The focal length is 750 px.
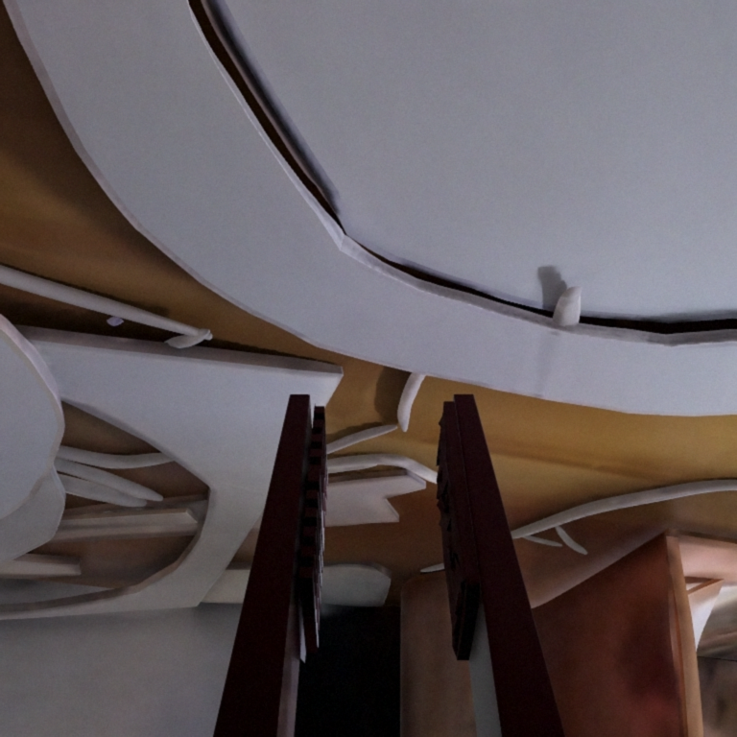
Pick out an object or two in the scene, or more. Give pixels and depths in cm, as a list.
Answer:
- small white scrap (568, 319): 19.6 cm
- thin white shaving (398, 460): 28.4 cm
- white disc (290, 267): 17.9 cm
- white sheet (149, 380): 22.4 cm
- long thin strip (107, 307): 20.4 cm

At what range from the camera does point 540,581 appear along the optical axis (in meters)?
0.416

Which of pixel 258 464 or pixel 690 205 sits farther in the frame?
pixel 258 464

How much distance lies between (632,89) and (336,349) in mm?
102

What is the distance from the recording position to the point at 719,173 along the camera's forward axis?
0.156m

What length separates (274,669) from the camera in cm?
10.0

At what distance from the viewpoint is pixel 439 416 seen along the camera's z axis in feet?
0.854

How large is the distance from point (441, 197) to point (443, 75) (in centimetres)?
3.1

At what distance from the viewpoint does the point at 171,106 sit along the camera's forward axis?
0.140 metres

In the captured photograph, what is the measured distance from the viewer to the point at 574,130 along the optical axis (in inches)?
5.84

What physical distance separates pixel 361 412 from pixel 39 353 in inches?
4.10

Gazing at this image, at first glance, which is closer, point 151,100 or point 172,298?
point 151,100

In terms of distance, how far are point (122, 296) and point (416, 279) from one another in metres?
0.082

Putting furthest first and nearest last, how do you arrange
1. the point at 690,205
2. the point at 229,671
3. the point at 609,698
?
1. the point at 609,698
2. the point at 690,205
3. the point at 229,671

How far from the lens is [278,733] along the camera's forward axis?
0.096 metres

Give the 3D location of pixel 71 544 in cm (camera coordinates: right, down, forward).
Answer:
(-15.4, 9.1, 38.9)

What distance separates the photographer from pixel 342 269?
0.588 feet

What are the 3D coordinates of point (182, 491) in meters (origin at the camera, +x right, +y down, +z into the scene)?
(-0.080, 0.053, 0.325)
